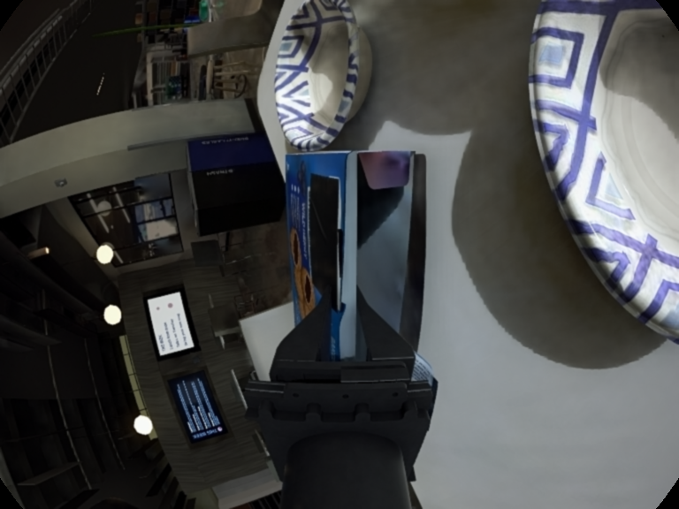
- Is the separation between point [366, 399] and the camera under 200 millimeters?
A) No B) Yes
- B) Yes
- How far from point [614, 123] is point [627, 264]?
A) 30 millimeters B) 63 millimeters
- B) 63 millimeters
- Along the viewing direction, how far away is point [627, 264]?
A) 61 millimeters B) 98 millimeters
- A) 61 millimeters
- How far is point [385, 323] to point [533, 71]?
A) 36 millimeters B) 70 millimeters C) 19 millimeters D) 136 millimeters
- D) 136 millimeters
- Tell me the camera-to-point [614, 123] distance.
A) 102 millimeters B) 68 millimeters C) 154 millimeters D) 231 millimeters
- B) 68 millimeters
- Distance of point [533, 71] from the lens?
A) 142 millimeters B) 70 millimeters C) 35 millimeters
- B) 70 millimeters
